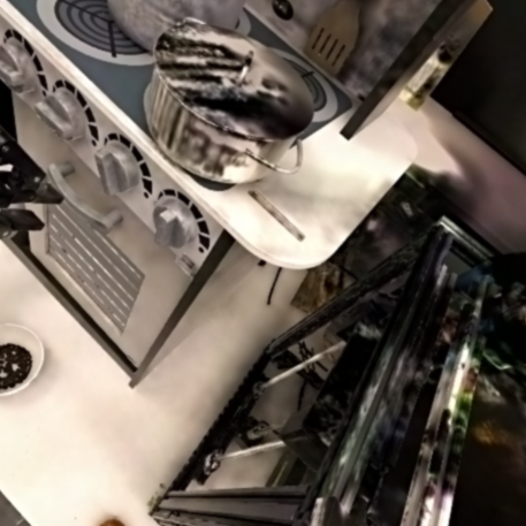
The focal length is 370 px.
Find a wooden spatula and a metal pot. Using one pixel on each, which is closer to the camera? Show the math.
Wooden spatula: at (345, 27), depth ≈ 39.3 cm
Metal pot: at (243, 93), depth ≈ 24.6 cm
Comparison: 24.6 < 39.3
Answer: metal pot
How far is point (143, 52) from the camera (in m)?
0.33
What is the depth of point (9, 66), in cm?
34.0
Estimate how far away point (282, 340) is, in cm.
72.1
